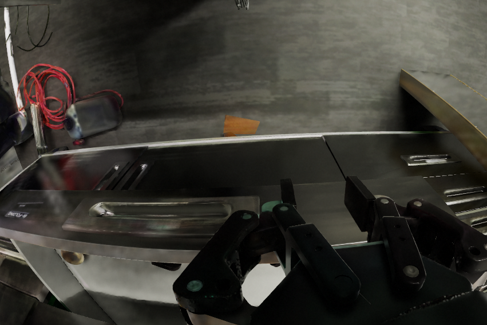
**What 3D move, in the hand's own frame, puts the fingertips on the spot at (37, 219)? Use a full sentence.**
Move the gripper 299 millimeters left, 55 millimeters down and 18 millimeters forward.

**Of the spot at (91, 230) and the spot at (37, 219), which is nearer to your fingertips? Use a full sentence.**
For the spot at (91, 230) versus the spot at (37, 219), the item nearer the tool tip is the spot at (91, 230).

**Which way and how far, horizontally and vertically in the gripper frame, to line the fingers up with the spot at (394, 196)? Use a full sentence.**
It's 90 millimeters right and 34 millimeters down in the gripper's frame.

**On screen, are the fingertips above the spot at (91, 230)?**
Yes.

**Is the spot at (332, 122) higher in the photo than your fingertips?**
Yes.

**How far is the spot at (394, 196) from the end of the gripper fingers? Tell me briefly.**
The spot at (394, 196) lies roughly 106 millimeters from the fingertips.

